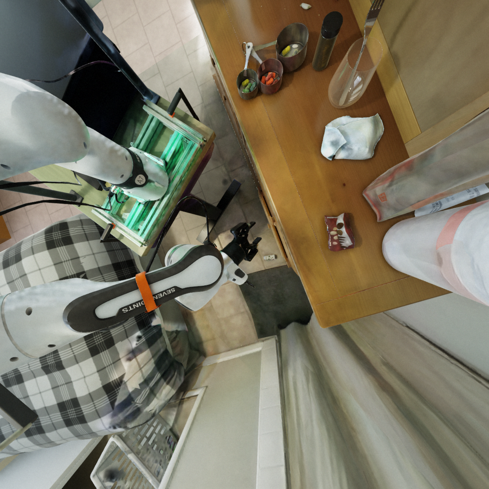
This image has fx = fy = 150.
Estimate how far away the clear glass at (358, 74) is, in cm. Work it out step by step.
Actual size ≈ 8.0 cm
Opposite edges: (339, 64), (370, 80)
Size in pixels = √((370 − 339)² + (80 − 64)²) = 35 px
Distance = focal length × actual size / size in pixels = 150 × 8.0 / 35 = 34.3 cm
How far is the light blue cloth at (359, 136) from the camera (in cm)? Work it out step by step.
Actual size ≈ 16.2 cm
Opposite edges: (322, 140), (381, 135)
Size in pixels = √((381 − 322)² + (140 − 135)²) = 59 px
Distance = focal length × actual size / size in pixels = 150 × 16.2 / 59 = 41.2 cm
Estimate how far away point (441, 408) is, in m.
0.55
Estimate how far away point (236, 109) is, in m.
0.47
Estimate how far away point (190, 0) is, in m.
0.48
